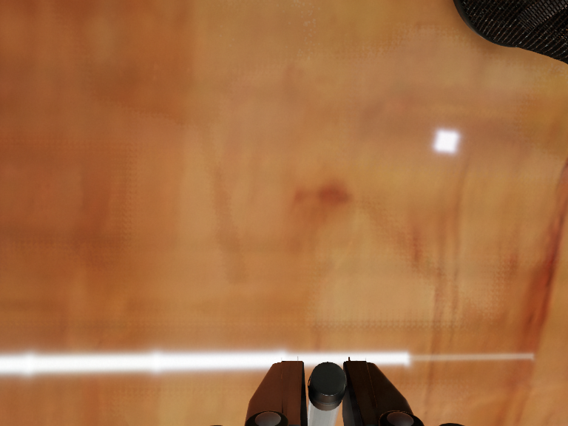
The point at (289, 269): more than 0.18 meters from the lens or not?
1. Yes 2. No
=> 1. Yes
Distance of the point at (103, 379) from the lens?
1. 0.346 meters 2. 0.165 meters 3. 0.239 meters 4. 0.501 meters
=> 1. 0.346 meters
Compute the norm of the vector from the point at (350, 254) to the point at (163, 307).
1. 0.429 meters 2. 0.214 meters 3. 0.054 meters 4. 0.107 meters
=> 4. 0.107 meters
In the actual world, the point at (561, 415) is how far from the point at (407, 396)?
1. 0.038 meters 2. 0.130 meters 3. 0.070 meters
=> 2. 0.130 meters
